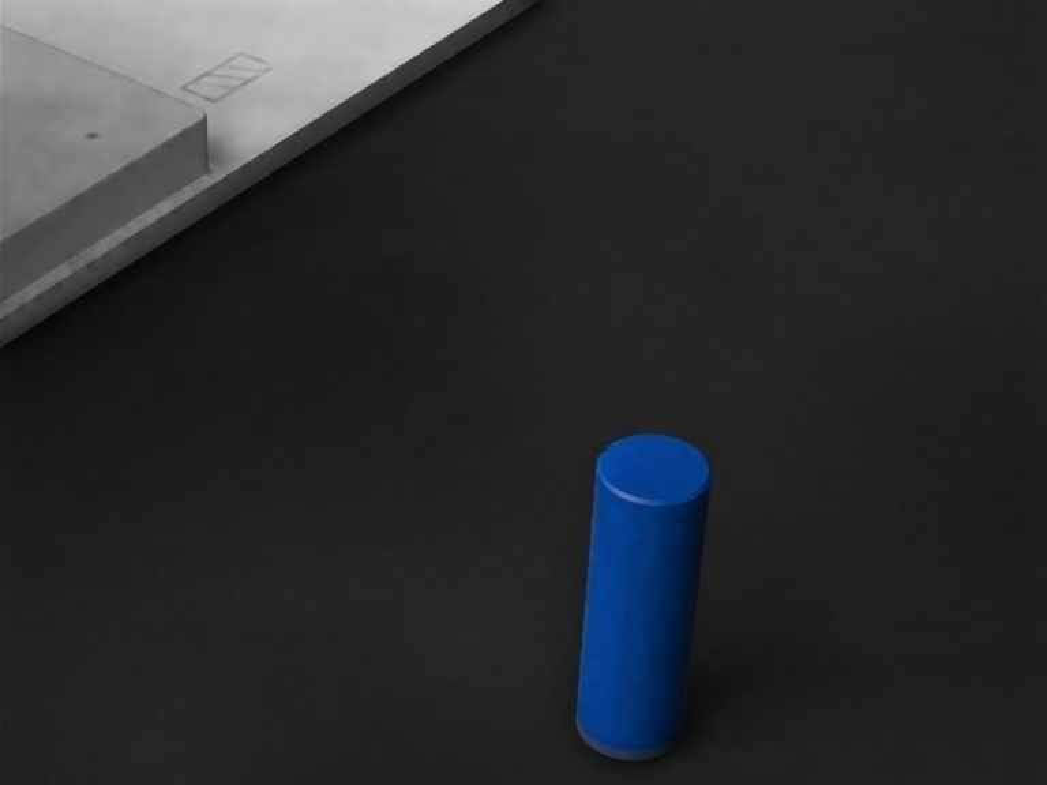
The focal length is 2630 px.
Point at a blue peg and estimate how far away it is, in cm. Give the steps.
Location: (642, 722)
Edge pixels: (586, 592), (697, 601)
Size in the image = √((697 - 586)² + (601 - 592)²) = 111 px
Real size ≈ 1.6 cm
Depth = focal length · real size / size in the image = 2630 · 1.6 / 111 = 37.9 cm
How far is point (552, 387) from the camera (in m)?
0.464
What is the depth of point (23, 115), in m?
0.491
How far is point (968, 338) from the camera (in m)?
0.483
